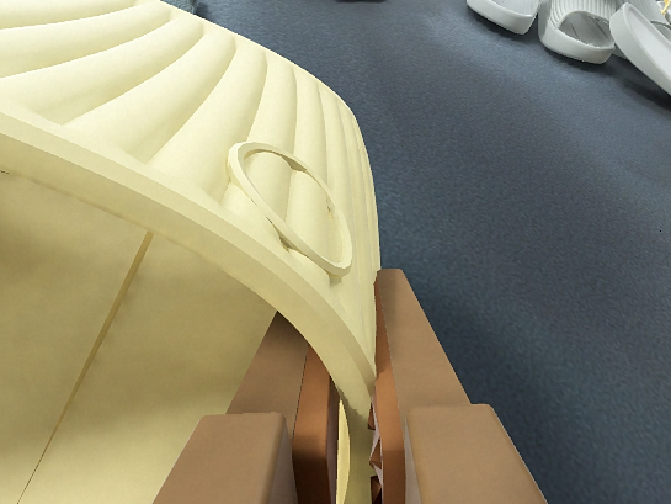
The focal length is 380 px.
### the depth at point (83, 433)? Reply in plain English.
Point (83, 433) sits about 2.6 inches away.

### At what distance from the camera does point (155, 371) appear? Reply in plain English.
About 3.0 inches from the camera.

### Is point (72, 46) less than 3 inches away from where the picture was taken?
Yep.

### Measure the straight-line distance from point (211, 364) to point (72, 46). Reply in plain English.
~2.3 inches

